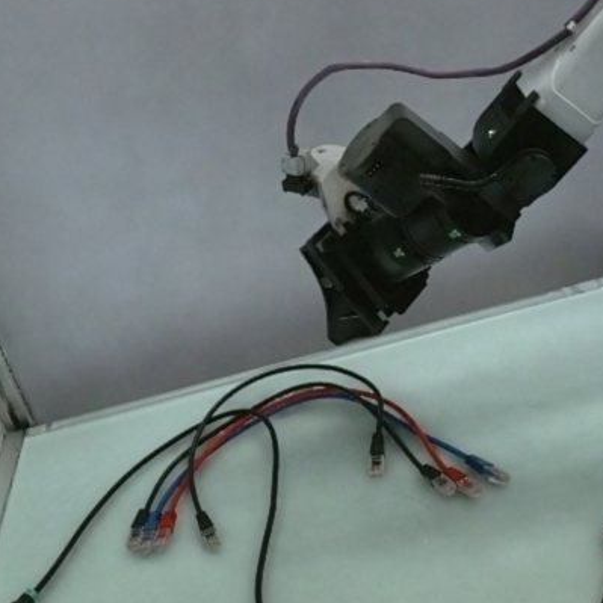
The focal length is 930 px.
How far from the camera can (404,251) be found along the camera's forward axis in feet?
2.444

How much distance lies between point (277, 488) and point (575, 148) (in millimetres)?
393

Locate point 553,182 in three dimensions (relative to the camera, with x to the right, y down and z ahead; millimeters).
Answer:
(182, -86, 671)

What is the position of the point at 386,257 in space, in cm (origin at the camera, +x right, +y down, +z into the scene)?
(6.9, -3.6, 76.0)

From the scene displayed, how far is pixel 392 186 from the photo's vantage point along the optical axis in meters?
0.692

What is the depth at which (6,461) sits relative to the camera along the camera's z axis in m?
1.045

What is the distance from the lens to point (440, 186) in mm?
699

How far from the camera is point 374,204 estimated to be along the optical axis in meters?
0.745

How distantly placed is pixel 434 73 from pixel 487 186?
0.371 feet

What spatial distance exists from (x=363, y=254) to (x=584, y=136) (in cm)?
20.2

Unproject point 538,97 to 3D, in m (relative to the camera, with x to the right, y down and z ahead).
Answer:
(0.169, -0.145, 0.658)

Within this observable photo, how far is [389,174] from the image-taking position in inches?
27.06

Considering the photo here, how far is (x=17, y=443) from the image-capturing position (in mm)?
1071

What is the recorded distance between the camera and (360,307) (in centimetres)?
79.2

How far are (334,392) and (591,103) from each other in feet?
1.344

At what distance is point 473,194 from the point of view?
0.708 m

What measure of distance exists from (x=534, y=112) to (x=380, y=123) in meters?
0.114
